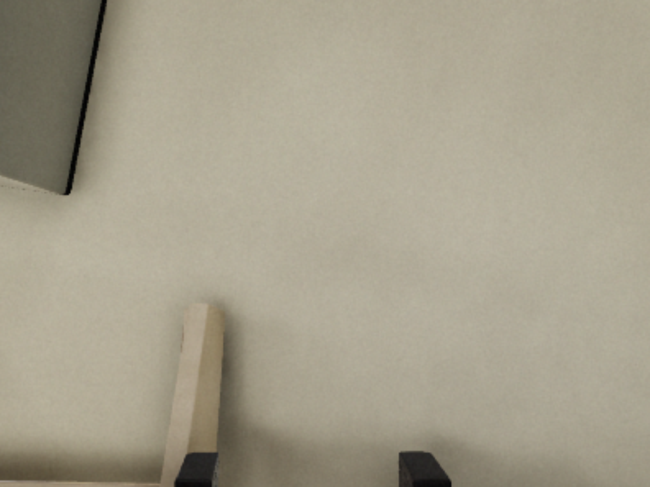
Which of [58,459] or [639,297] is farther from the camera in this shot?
[58,459]

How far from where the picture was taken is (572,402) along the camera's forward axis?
0.188 m

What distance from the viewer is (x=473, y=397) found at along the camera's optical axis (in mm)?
192

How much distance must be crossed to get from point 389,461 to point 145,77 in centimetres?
12.9

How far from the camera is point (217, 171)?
210mm

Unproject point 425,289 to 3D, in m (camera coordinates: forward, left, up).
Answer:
(0.196, -0.026, -0.012)

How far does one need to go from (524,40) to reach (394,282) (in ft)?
0.240

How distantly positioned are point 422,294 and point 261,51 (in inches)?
3.27

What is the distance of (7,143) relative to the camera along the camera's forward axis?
18.2cm

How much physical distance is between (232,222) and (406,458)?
81 mm

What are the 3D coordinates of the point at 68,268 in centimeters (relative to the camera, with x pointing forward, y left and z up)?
(21.5, 7.6, -0.7)

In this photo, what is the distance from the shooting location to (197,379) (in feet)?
0.589

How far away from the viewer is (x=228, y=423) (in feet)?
0.662

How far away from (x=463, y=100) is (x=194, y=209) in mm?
81

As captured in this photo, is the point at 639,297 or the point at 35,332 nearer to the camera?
the point at 639,297

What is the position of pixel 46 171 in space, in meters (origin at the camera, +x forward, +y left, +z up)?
(0.201, 0.078, 0.020)

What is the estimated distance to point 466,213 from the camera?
0.644 feet

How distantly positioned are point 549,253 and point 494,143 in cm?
3.2

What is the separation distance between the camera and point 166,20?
217mm

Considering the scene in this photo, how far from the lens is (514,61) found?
198mm

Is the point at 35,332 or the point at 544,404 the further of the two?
the point at 35,332
